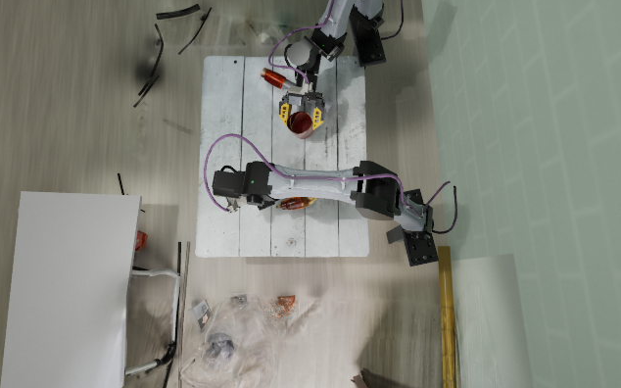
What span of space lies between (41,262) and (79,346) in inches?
10.72

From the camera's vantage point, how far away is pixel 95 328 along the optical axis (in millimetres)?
1162

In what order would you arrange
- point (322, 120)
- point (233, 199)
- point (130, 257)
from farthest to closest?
point (130, 257) → point (322, 120) → point (233, 199)

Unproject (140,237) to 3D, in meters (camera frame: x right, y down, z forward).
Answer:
(-0.580, 0.149, 1.394)

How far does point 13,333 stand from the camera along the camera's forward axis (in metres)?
1.153

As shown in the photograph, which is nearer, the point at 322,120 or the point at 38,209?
the point at 322,120

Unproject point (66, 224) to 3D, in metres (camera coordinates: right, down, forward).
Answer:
(-0.732, 0.092, 1.222)

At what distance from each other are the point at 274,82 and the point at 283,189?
531 millimetres

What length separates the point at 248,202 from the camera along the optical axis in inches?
32.47

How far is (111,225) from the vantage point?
122.5 centimetres

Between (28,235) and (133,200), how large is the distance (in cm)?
31.7

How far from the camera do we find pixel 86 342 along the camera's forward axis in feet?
3.784

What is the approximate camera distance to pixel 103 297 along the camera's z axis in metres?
1.181

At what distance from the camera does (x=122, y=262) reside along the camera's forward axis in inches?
47.38

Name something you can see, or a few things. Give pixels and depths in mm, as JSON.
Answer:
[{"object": "white folding furniture", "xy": [69, 351], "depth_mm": 1147}, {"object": "clear plastic bag", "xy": [241, 339], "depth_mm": 1321}, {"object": "dark red open cylinder", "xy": [295, 121], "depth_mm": 1173}, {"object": "grey pipe", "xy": [271, 75], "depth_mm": 1210}, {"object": "small card box", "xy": [202, 313], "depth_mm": 1380}, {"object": "long yellow-brown bar", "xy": [443, 276], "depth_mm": 1401}]

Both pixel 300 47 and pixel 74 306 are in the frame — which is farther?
pixel 74 306

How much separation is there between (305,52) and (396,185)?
42.3cm

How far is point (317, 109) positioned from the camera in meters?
1.088
